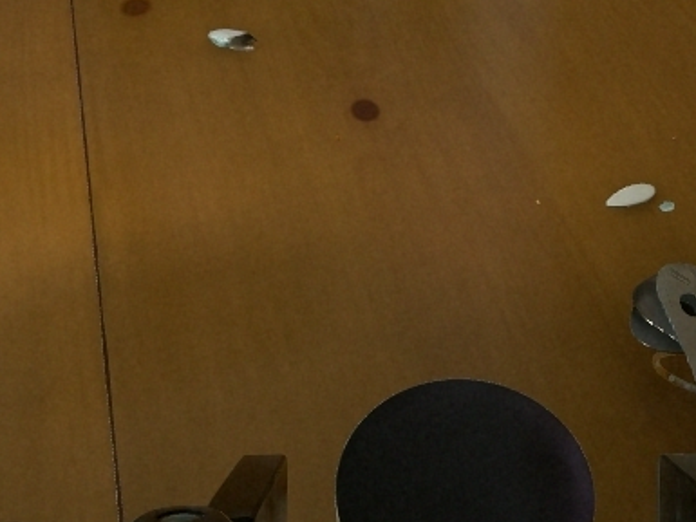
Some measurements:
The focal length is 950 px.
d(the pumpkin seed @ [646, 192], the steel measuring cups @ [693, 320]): 96 mm
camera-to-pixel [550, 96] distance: 376 mm
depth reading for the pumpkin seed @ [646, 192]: 332 mm
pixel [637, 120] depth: 364 mm
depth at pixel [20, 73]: 395 mm
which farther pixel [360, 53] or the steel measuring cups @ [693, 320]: pixel [360, 53]
